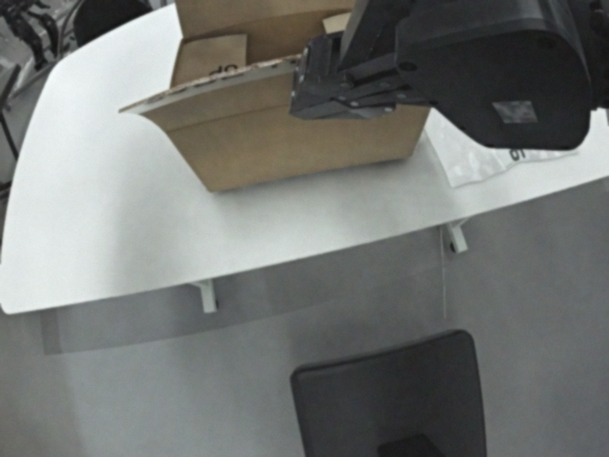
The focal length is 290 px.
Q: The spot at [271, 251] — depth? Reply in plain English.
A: About 27.7 centimeters from the camera.
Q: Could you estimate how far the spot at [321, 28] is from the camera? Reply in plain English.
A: Close to 27.0 centimeters.
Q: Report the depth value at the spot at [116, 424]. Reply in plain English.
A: The spot at [116, 424] sits about 90.2 centimeters away.
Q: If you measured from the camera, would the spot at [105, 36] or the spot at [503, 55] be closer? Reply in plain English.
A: The spot at [503, 55] is nearer the lens.
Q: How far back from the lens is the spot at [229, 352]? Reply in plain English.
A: Looks like 99.2 centimeters.
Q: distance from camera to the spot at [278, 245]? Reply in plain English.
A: The spot at [278, 245] sits about 27.9 centimeters away.
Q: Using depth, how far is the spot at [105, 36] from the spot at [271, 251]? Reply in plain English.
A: They're about 65.0 centimeters apart.
